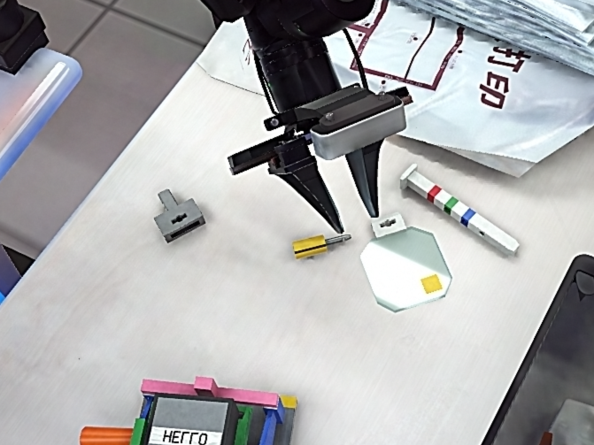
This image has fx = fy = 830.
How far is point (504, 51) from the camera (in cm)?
84.0
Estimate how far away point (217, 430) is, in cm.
62.2
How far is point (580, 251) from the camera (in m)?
0.763
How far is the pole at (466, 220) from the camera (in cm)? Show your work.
Actual size: about 12.9 cm
Opposite edges: (404, 172), (512, 256)
Size in pixels = sqrt((512 - 404)^2 + (256 - 172)^2) = 137 px
Depth = focal length * actual size / size in pixels = 830 * 12.9 / 137 = 78.2 cm
